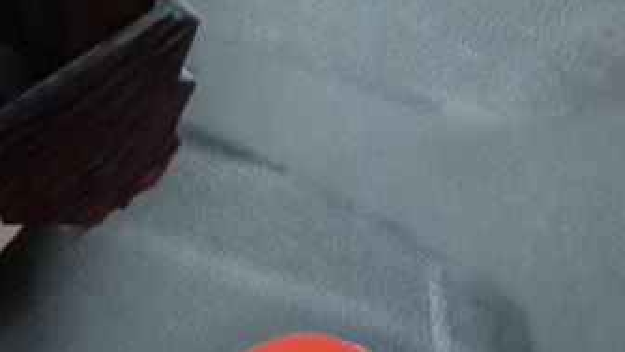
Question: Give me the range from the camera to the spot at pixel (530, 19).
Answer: 18.8 cm.

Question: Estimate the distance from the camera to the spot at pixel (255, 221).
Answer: 16.8 cm.

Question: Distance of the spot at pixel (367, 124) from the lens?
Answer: 17.7 cm.

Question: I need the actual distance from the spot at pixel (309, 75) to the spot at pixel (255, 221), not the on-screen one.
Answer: 3.3 cm.

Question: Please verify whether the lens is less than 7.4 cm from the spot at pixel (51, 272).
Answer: No.

